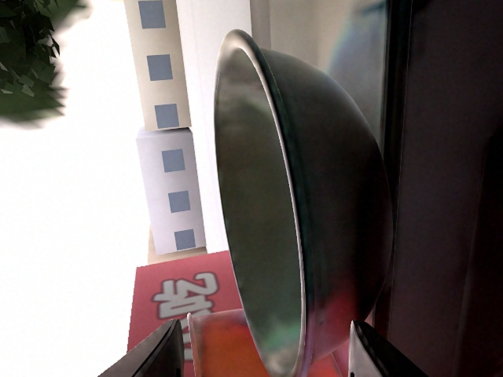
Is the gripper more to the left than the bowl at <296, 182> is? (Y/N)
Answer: Y
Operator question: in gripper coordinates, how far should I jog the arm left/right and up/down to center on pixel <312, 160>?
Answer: The sideways and vertical offset from the gripper's axis to pixel <312, 160> is 0.017 m right and 0.037 m up.
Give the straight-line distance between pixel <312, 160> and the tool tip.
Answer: Pixel <312, 160> lies roughly 0.062 m from the fingertips.
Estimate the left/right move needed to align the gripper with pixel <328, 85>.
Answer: The lateral offset of pixel <328, 85> from the gripper fingertips is 0.027 m right.
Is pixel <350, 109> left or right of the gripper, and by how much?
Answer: To line the gripper up with pixel <350, 109>, it needs to move 0.036 m right.
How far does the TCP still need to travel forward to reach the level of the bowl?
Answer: The forward distance from the fingertips along the approach axis to the bowl is 0.033 m.
